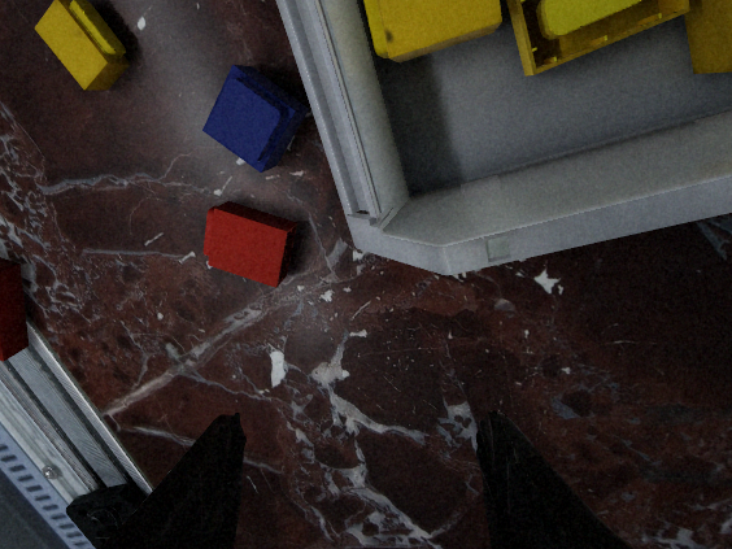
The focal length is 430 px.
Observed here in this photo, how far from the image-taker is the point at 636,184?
4.99 inches

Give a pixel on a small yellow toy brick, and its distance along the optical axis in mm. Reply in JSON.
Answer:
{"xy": [83, 34], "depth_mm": 189}

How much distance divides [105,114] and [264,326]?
13.7cm

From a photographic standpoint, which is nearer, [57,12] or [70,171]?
[57,12]

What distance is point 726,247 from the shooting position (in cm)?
19.3

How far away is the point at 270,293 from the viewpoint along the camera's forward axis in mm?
242

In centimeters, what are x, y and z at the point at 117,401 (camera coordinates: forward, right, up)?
(29.7, -17.4, -8.9)

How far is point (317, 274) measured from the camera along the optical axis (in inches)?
9.15

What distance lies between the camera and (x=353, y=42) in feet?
0.550

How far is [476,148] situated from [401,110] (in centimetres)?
3.7

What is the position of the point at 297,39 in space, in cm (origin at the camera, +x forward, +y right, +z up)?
(15.8, -2.5, 8.5)

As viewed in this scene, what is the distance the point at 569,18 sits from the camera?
0.150 meters

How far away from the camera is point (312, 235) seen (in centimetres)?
22.4

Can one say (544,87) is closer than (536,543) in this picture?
No

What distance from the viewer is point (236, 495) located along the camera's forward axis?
96 millimetres

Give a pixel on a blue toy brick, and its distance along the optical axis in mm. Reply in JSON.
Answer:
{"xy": [236, 123], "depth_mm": 184}

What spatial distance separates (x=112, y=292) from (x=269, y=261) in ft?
0.386

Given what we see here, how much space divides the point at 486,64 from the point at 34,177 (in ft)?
0.803

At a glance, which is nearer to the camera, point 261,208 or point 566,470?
point 261,208

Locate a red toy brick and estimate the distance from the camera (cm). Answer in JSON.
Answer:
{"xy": [261, 257], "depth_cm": 21.6}
